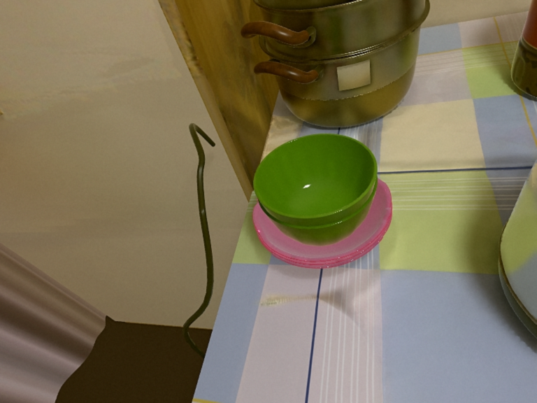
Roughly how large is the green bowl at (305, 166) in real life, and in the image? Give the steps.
Actual size ≈ 14.9 cm
Edges: (253, 179), (375, 179)
Apparent size = 375 − 253 = 122 px
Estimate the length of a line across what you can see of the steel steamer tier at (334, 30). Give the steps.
Actual size ≈ 25.1 cm
Edges: (240, 30), (410, 30)
Apparent size = 410 − 240 = 170 px
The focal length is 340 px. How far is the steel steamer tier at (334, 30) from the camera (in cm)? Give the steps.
Distance = focal length × actual size ÷ apparent size = 340 × 25.1 ÷ 170 = 50.2 cm
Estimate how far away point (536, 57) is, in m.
0.521
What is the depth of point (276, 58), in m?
0.555
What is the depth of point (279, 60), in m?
0.573
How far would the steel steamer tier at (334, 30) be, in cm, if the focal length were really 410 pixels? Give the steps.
Distance = focal length × actual size ÷ apparent size = 410 × 25.1 ÷ 170 = 60.5 cm
